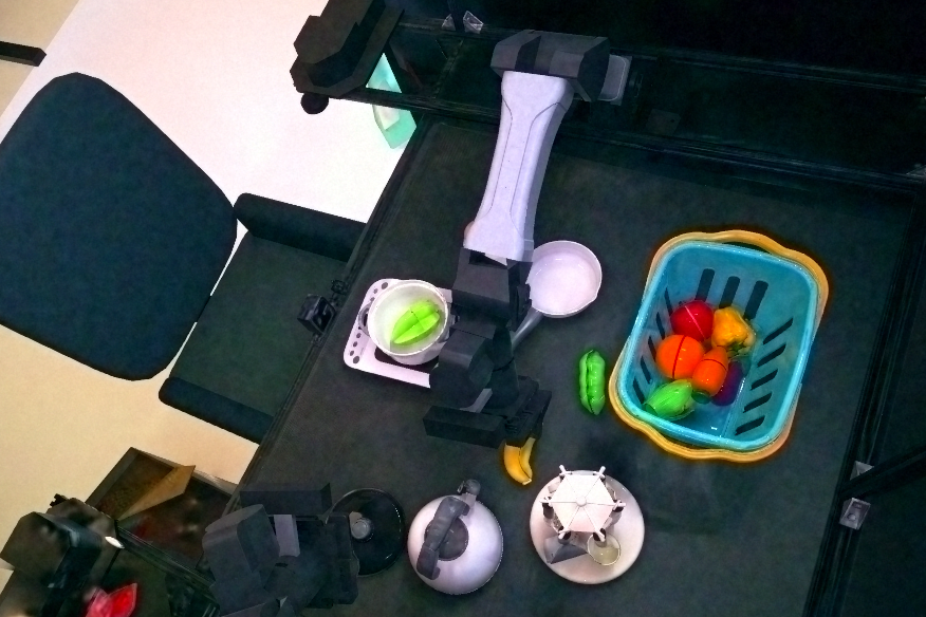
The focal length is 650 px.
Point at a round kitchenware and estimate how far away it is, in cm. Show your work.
Position in the image: (457, 581)
Edge pixels: (433, 499), (477, 589)
Size in the image = sqrt((477 - 433)^2 + (589 - 499)^2) = 100 px
Actual size ≈ 12.3 cm
Distance from the camera = focal length * actual size / size in the image = 650 * 12.3 / 100 = 80.0 cm
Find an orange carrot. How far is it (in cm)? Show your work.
Position in the image: (707, 376)
Edge pixels: (696, 401), (716, 362)
Size in the image = sqrt((716 - 696)^2 + (401 - 362)^2) = 44 px
Actual size ≈ 5.3 cm
Distance from the camera = focal length * actual size / size in the image = 650 * 5.3 / 44 = 78.3 cm
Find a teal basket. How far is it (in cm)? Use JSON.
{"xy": [711, 430], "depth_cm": 83.0}
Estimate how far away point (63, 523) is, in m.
0.957
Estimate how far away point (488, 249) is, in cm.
67.6
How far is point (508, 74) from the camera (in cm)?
64.5
